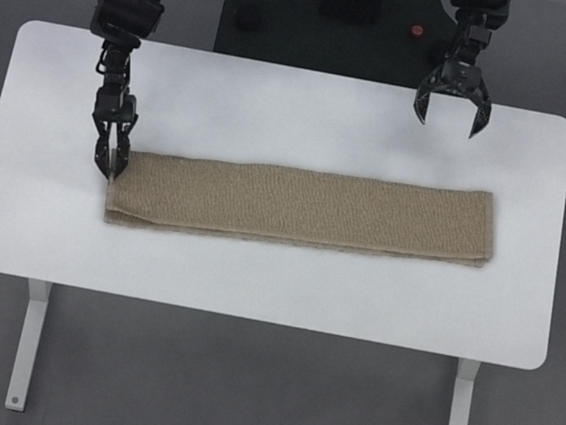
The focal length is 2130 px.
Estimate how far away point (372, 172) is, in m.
4.43
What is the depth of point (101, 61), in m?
4.25
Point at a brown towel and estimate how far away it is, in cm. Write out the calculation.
Pixel: (427, 213)
Edges: (107, 185), (493, 229)
Apparent span = √((493 - 107)² + (229 - 185)²) = 388 px
Physical span ≈ 79.4 cm
Depth = focal length × physical span / apparent span = 2130 × 79.4 / 388 = 435.9 cm
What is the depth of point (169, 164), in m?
4.38
